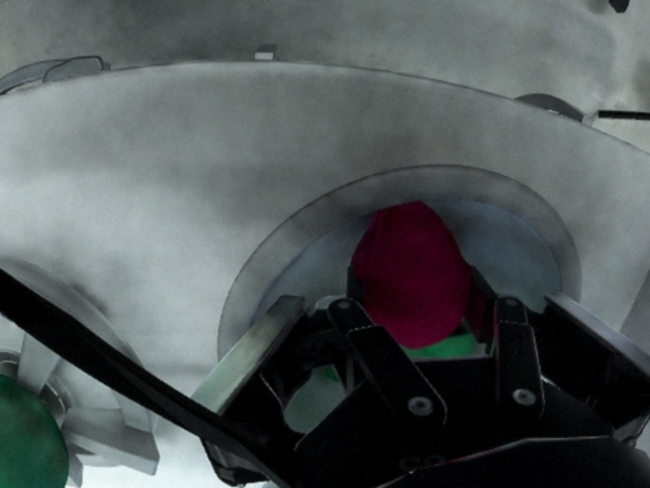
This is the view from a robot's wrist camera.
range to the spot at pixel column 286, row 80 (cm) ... 9.0
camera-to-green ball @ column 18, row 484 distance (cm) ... 7.0
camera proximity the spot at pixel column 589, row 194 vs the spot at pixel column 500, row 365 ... spot at pixel column 500, row 365
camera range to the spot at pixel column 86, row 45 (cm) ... 41.2
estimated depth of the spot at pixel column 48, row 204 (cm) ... 9.6
